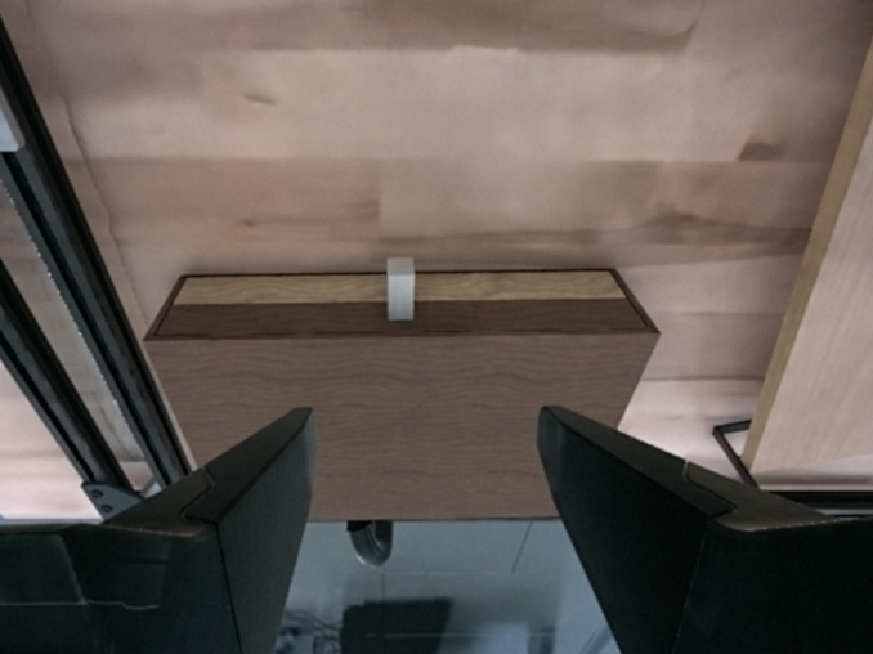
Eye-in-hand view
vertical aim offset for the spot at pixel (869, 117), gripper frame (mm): 73 up
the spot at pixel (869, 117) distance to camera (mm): 185
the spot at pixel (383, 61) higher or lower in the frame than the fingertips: higher
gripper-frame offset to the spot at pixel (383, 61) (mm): 11 to the left, 97 up, 143 forward
